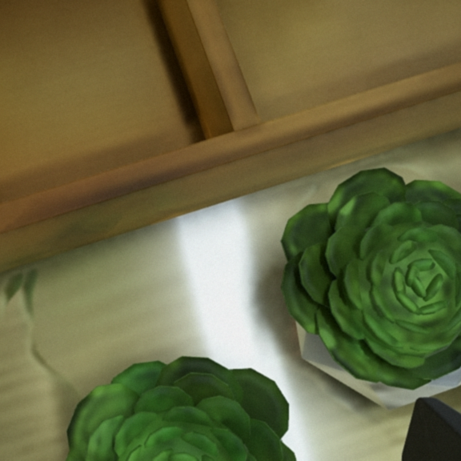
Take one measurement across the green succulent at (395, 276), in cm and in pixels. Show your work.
Actual size ≈ 6.5 cm
Endpoints: (335, 377), (450, 187)
Size in pixels = √((450 − 335)² + (377 − 187)²) = 222 px
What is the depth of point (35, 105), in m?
0.255
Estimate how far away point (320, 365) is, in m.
0.218
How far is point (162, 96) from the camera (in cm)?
25.6
